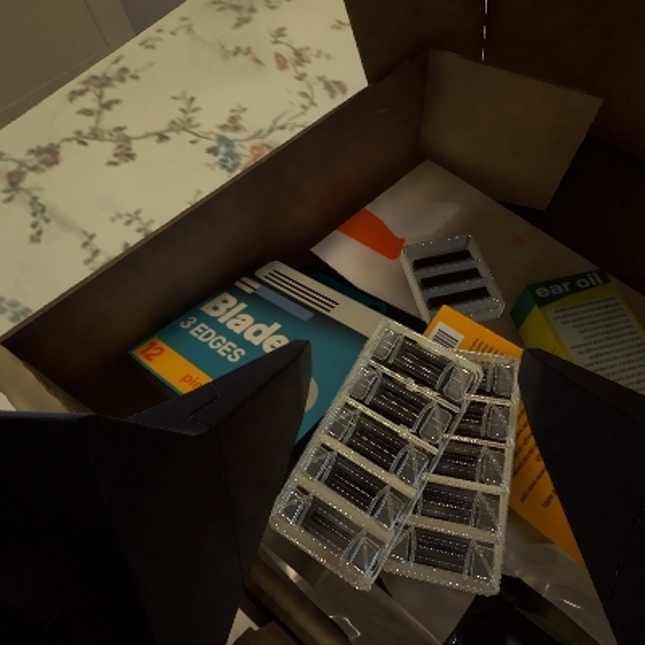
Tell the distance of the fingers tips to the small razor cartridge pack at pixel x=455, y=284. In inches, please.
It measures 4.6 in.
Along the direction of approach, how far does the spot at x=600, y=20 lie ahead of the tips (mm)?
About 162 mm along the axis.
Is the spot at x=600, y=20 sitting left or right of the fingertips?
Right.
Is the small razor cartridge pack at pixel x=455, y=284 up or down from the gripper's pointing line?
Go down.
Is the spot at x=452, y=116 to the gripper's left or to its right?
Pretty sure it's right.
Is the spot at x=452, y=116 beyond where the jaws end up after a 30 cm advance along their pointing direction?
no
